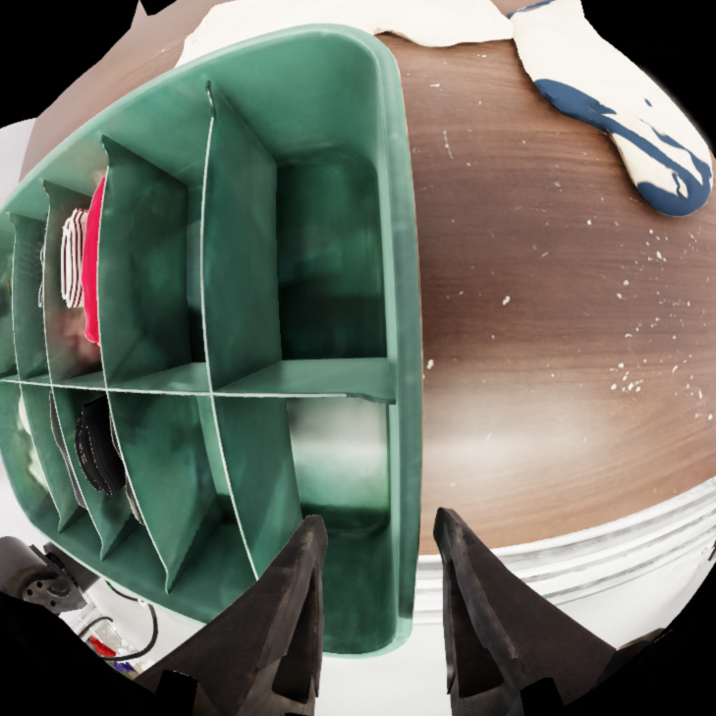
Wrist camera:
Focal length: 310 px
Depth estimate for the spot at (295, 258), please.
Answer:
about 148 millimetres
Please tell me the depth of the spot at (80, 328) as seen from the camera.
Answer:
about 129 millimetres
Which of these is closer to the viewer: the spot at (229, 461) or the spot at (516, 260)?
Answer:
the spot at (229, 461)
Using depth, how far is the spot at (80, 328) from the spot at (714, 340)?
Answer:
about 427 millimetres
So how far away from us is the spot at (525, 193) in this picture?
Answer:
about 130 millimetres
Let me know the depth of the spot at (635, 397).
Answer:
about 136 millimetres
What's the depth of the spot at (714, 340) in this frame?
Answer:
about 119 millimetres
